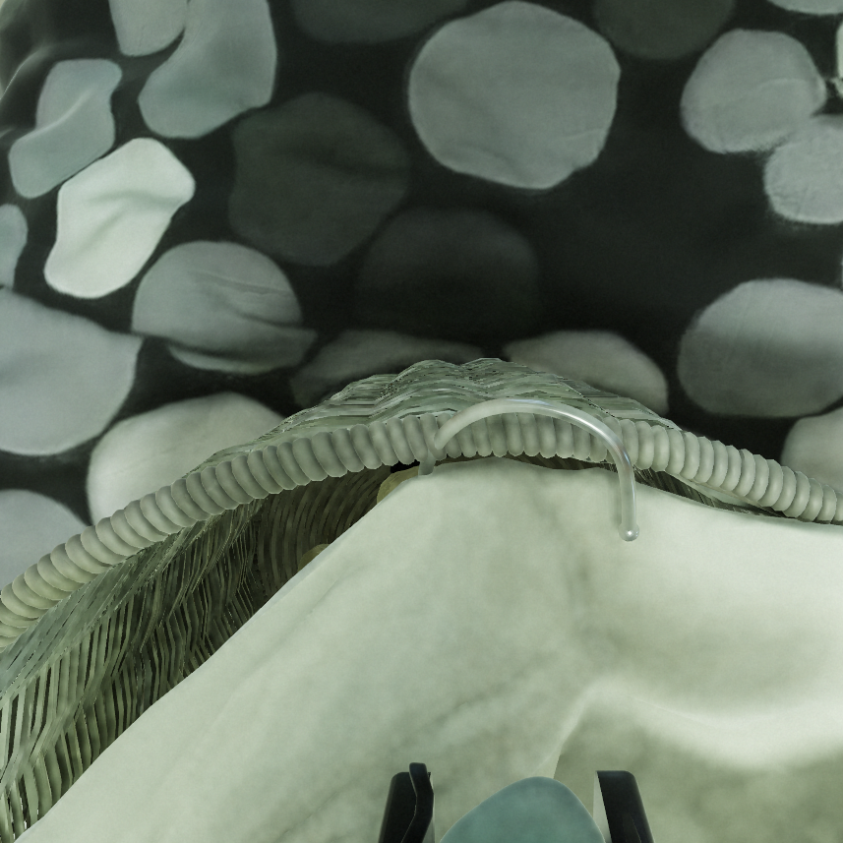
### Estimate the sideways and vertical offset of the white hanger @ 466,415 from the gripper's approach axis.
left: 0.8 cm, up: 6.2 cm

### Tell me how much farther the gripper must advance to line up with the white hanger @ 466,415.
2.4 cm

